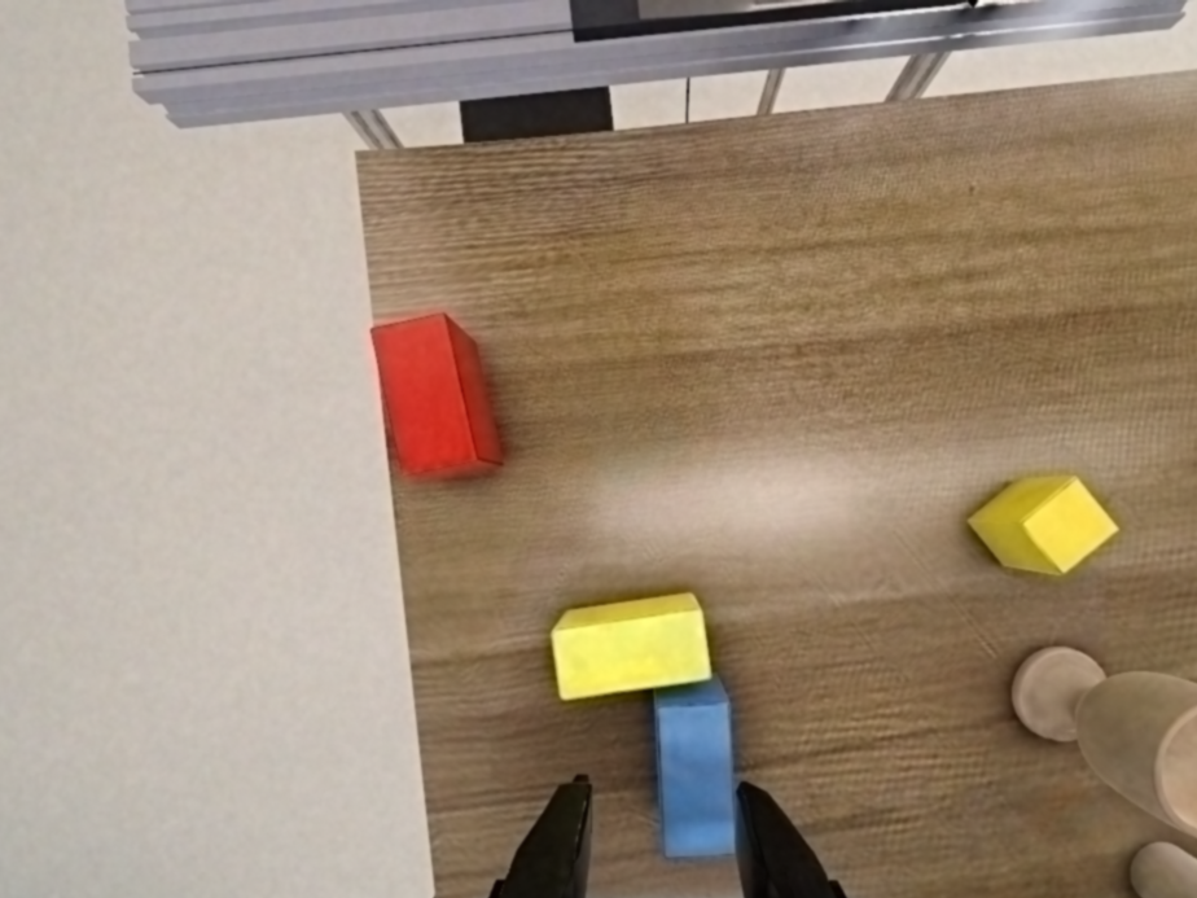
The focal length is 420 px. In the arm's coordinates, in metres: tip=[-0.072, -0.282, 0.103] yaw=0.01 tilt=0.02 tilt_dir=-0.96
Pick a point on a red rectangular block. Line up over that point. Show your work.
Red rectangular block: at (454, 430)
Spot straight below the gripper: (661, 779)
Offset right in the image: about -0.082 m
Offset up in the image: about 0.137 m
Image right, in the arm's axes = (cos(yaw), sin(yaw)) = (cos(0.01), sin(0.01)) = (1.000, 0.010)
Image up, in the arm's axes = (-sin(yaw), cos(yaw)) = (-0.010, 1.000)
Move = offset right * image right + offset up * image up = -0.082 * (1.000, 0.010) + 0.137 * (-0.010, 1.000) = (-0.083, 0.136) m
Target = tip + move = (-0.072, -0.282) + (-0.083, 0.136) = (-0.155, -0.146) m
Distance to move = sqrt((-0.083)^2 + 0.136^2) = 0.159 m
Lined up already (within 0.02 m)? 0.159 >= 0.02, so no
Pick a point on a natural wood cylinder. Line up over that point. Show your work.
Natural wood cylinder: at (1192, 890)
Spot straight below the gripper: (661, 779)
Offset right in the image: about 0.223 m
Offset up in the image: about -0.055 m
Image right, in the arm's axes = (cos(yaw), sin(yaw)) = (cos(0.01), sin(0.01)) = (1.000, 0.010)
Image up, in the arm's axes = (-sin(yaw), cos(yaw)) = (-0.010, 1.000)
Move = offset right * image right + offset up * image up = 0.223 * (1.000, 0.010) + (-0.055) * (-0.010, 1.000) = (0.224, -0.053) m
Target = tip + move = (-0.072, -0.282) + (0.224, -0.053) = (0.152, -0.335) m
Distance to move = sqrt(0.224^2 + (-0.053)^2) = 0.230 m
Lined up already (within 0.02 m)? 0.230 >= 0.02, so no
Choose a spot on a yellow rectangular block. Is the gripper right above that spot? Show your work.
Yellow rectangular block: at (657, 627)
Spot straight below the gripper: (661, 779)
Offset right in the image: about -0.001 m
Offset up in the image: about 0.059 m
Image right, in the arm's axes = (cos(yaw), sin(yaw)) = (cos(0.01), sin(0.01)) = (1.000, 0.010)
Image up, in the arm's axes = (-sin(yaw), cos(yaw)) = (-0.010, 1.000)
Move = offset right * image right + offset up * image up = -0.001 * (1.000, 0.010) + 0.059 * (-0.010, 1.000) = (-0.002, 0.059) m
Target = tip + move = (-0.072, -0.282) + (-0.002, 0.059) = (-0.074, -0.223) m
Distance to move = sqrt((-0.002)^2 + 0.059^2) = 0.059 m
Lined up (within 0.02 m)? 0.059 >= 0.02, so no
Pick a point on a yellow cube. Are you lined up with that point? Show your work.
Yellow cube: at (1040, 534)
Spot straight below the gripper: (661, 779)
Offset right in the image: about 0.151 m
Offset up in the image: about 0.095 m
Image right, in the arm's axes = (cos(yaw), sin(yaw)) = (cos(0.01), sin(0.01)) = (1.000, 0.010)
Image up, in the arm's axes = (-sin(yaw), cos(yaw)) = (-0.010, 1.000)
Move = offset right * image right + offset up * image up = 0.151 * (1.000, 0.010) + 0.095 * (-0.010, 1.000) = (0.150, 0.097) m
Target = tip + move = (-0.072, -0.282) + (0.150, 0.097) = (0.078, -0.185) m
Distance to move = sqrt(0.150^2 + 0.097^2) = 0.179 m
Lined up (within 0.02 m)? 0.179 >= 0.02, so no
